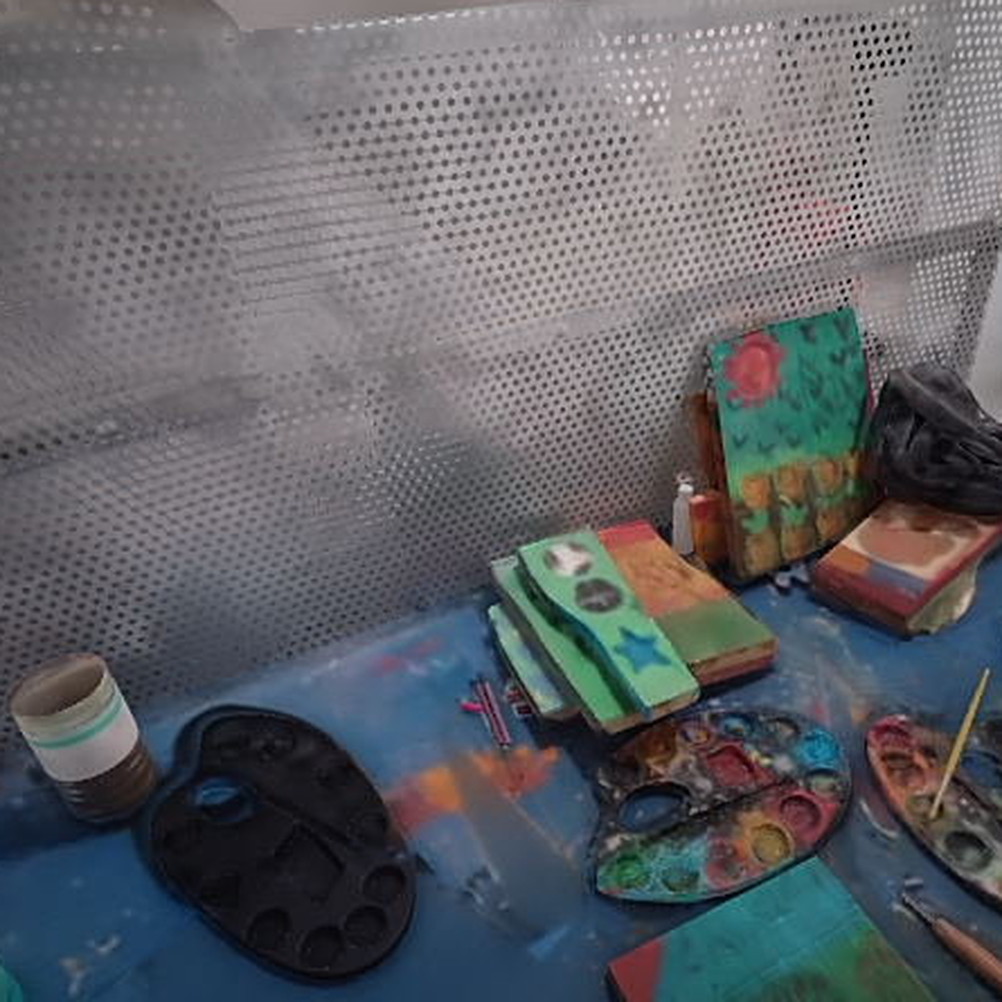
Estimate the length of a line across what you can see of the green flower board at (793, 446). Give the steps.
Actual span ≈ 22.9 cm
Edges: (776, 324), (809, 553)
Apparent span = sqrt((809 - 776)^2 + (553 - 324)^2) = 231 px
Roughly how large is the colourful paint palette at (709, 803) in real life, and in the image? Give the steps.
Actual span ≈ 16.9 cm
Edges: (612, 803), (846, 803)
Apparent span = 846 - 612 = 234 px
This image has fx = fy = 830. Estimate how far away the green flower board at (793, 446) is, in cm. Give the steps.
Distance from the camera = focal length * actual span / apparent span = 830 * 22.9 / 231 = 82.3 cm
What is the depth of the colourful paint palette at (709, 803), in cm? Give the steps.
Distance from the camera = focal length * actual span / apparent span = 830 * 16.9 / 234 = 59.9 cm
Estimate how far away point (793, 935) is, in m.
0.520
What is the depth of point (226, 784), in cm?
63.8
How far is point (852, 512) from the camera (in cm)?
85.4
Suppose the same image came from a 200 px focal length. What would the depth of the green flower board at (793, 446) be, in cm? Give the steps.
Distance from the camera = focal length * actual span / apparent span = 200 * 22.9 / 231 = 19.8 cm
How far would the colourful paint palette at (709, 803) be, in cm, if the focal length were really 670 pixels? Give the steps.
Distance from the camera = focal length * actual span / apparent span = 670 * 16.9 / 234 = 48.4 cm
